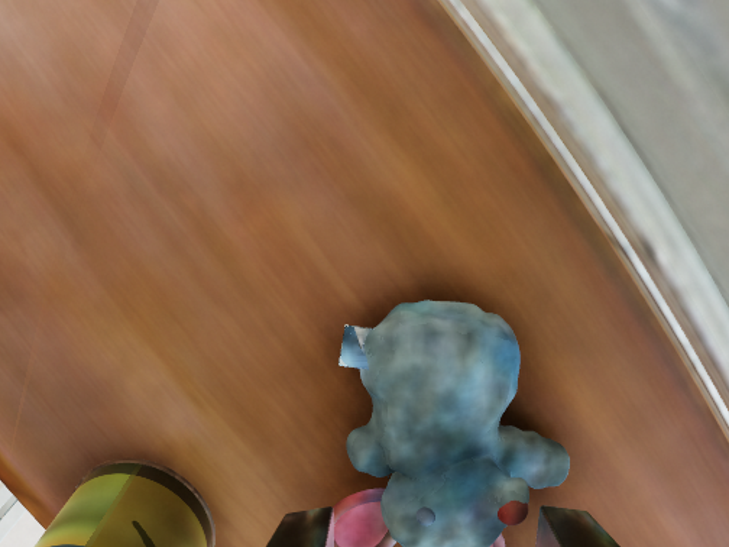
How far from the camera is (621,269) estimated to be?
0.175 meters

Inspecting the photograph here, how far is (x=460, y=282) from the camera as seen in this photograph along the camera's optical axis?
0.578ft

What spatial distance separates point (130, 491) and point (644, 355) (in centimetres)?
13.5

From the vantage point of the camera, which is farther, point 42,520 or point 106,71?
point 42,520

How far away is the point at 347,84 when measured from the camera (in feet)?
0.548

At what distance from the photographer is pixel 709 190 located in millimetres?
106

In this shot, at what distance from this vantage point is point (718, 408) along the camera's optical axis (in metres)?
0.168

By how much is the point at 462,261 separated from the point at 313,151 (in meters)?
0.044

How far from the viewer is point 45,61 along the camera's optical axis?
0.544ft

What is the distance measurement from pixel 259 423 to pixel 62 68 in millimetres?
102

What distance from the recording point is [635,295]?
0.176 metres

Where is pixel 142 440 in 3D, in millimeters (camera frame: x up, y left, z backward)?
(-44, 59, -186)

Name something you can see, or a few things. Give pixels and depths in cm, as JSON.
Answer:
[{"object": "blue stuffed toy", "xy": [433, 411], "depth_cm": 15.6}]

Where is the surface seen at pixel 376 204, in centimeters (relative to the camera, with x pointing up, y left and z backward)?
(1.6, -0.3, -17.3)

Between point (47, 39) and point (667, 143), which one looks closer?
point (667, 143)

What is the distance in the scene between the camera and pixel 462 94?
0.167m

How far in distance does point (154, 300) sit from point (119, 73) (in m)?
0.057
